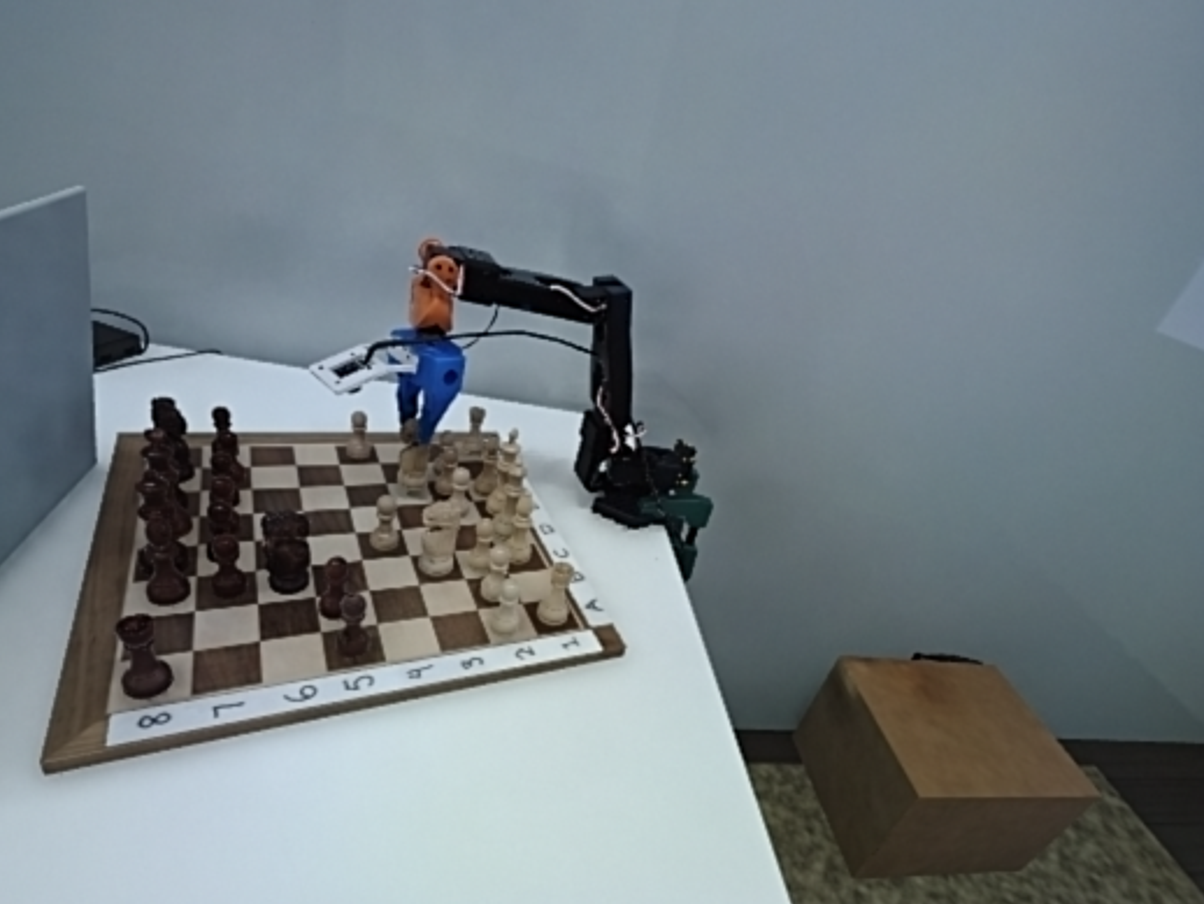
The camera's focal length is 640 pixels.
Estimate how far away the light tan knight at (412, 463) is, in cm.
64.9
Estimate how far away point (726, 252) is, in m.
0.857
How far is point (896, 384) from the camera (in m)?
1.014
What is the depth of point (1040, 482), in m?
1.180
